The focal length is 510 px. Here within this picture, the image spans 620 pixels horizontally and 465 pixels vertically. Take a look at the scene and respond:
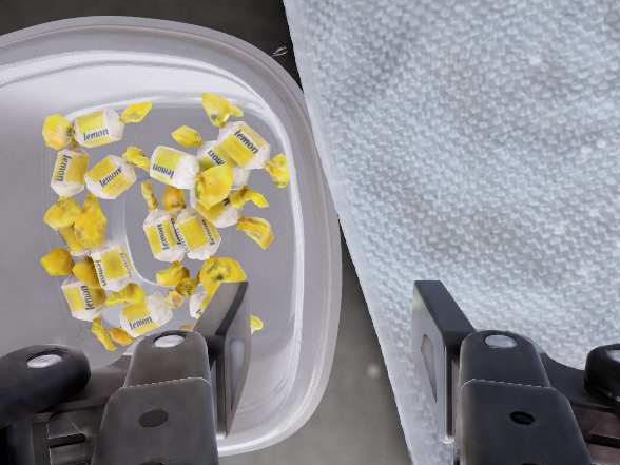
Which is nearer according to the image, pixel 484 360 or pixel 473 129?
pixel 484 360

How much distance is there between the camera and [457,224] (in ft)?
0.70

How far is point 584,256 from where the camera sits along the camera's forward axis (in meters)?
0.21

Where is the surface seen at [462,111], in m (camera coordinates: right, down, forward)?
(0.062, -0.050, 0.204)

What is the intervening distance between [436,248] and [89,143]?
16.6 centimetres

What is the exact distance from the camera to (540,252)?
21.0 centimetres

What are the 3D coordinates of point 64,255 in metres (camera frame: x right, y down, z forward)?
(-0.123, 0.011, 0.257)

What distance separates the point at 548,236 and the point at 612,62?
71 mm

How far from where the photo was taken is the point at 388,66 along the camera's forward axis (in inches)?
8.15

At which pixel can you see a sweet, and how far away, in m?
(248, 147), 0.221 m

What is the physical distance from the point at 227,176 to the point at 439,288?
0.13 meters

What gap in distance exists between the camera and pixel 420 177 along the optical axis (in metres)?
0.22

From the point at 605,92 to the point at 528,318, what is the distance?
96 millimetres

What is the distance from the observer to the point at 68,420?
0.250 ft

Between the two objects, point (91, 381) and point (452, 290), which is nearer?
point (91, 381)

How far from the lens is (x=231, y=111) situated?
22.3 centimetres

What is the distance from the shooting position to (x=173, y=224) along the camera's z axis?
0.24m
